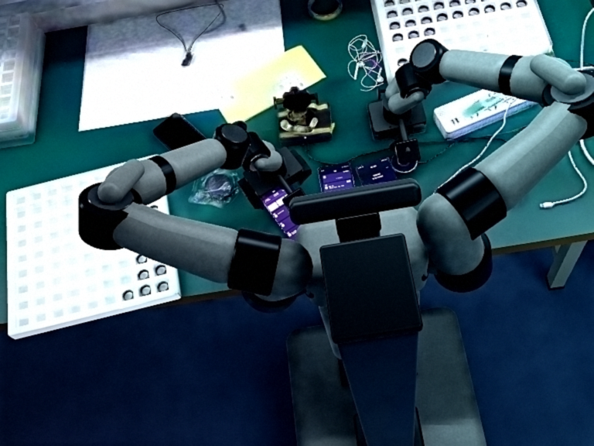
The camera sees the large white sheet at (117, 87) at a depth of 6 ft.
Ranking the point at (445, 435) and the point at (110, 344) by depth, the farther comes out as the point at (110, 344).
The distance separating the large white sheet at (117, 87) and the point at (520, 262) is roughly 4 ft.
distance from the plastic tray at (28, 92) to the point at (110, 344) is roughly 3 ft
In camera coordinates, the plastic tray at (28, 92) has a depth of 5 ft.
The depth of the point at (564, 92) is 3 ft.
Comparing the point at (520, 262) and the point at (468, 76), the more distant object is the point at (520, 262).
